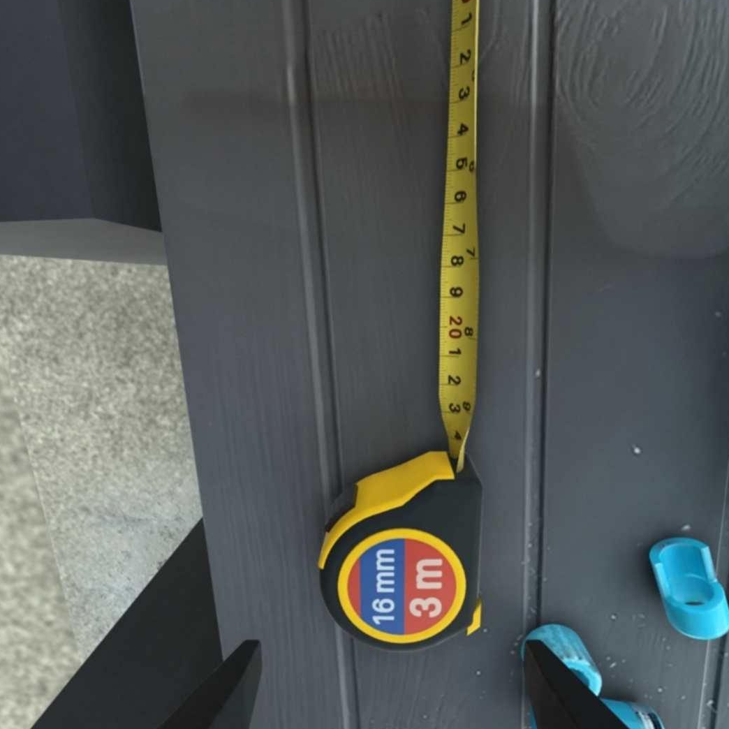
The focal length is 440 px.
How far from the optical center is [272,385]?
16.9 centimetres

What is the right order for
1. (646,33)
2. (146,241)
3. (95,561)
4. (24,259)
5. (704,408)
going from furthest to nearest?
(95,561) → (24,259) → (146,241) → (704,408) → (646,33)

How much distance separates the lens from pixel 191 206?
15.9 centimetres

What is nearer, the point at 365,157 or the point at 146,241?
the point at 365,157

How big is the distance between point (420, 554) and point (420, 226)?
0.363ft

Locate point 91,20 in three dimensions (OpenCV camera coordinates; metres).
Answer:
(-0.098, -0.124, 0.168)

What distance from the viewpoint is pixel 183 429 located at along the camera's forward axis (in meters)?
0.965

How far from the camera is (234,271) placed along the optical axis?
0.162m

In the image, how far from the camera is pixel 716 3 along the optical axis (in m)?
0.135

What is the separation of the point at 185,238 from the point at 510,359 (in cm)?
12.5

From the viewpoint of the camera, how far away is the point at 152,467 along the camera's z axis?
3.248 feet

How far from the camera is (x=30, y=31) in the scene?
0.504 ft

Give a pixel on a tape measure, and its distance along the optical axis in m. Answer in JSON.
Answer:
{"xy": [405, 555], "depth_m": 0.141}

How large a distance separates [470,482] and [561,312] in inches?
2.76

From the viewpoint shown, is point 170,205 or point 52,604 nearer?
point 170,205

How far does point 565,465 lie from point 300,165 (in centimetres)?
14.8

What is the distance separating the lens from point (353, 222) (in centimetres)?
15.6

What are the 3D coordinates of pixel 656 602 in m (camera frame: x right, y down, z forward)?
(0.122, 0.100, 0.175)
